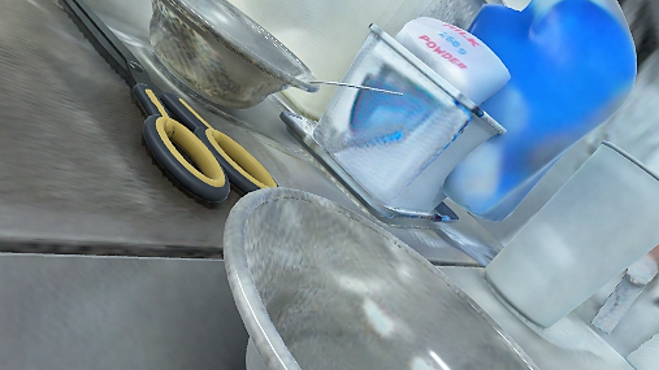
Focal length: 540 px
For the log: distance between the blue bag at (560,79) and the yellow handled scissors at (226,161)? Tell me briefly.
Best guess: 0.32 metres.
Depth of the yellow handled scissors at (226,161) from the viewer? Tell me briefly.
It's 0.26 metres away.
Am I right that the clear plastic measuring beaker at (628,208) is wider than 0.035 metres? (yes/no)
Yes.
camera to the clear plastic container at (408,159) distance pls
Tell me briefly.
Close to 0.38 metres.
